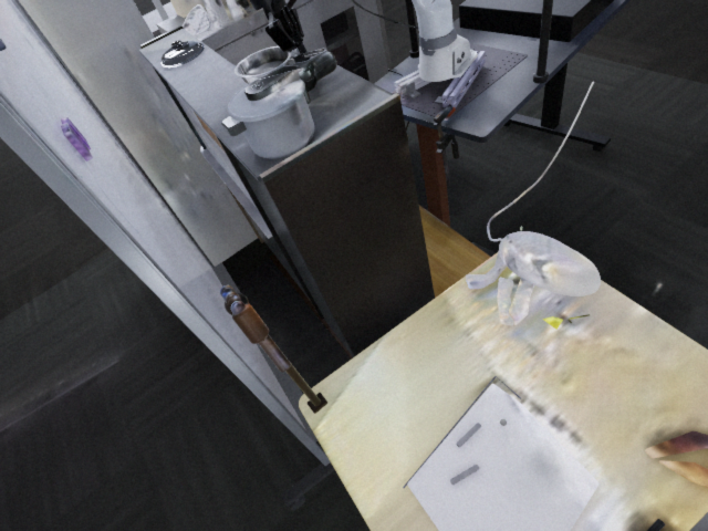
- I wonder if the purple magnet seen at (75, 139) is further away from the camera than the glass pot lid seen at (179, 53). Return a boolean.
= False
- Can you tell how far the spot at (552, 35) is from the camera? [cm] Number only.
= 157.8
- Camera-to-large pot seen at (274, 138) range? [cm] Number only.
= 68.9
- What is the distance between the camera and the spot at (282, 101)? [cm] Number only.
= 66.1
